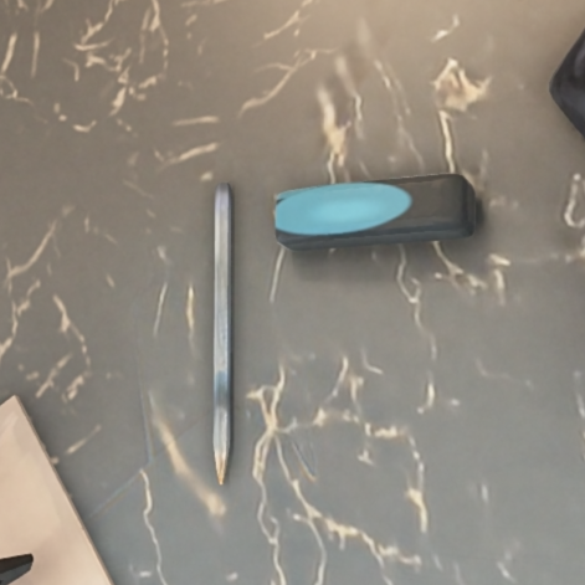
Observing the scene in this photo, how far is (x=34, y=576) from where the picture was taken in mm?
724

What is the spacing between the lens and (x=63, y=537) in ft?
2.371

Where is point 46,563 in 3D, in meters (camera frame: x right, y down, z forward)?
(-0.116, 0.127, 0.723)

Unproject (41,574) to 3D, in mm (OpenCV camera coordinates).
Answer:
(-118, 132, 722)

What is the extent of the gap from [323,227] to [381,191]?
3.1 cm

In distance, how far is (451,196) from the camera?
66.6 centimetres

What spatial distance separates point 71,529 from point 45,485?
0.087 feet

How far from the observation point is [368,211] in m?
0.679

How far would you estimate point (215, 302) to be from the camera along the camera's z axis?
72.0 cm

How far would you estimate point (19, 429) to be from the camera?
746mm

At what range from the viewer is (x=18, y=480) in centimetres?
73.9

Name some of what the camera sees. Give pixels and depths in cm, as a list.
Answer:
- grey pen (224, 403): 70.6 cm

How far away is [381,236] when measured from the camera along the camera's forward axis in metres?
0.682
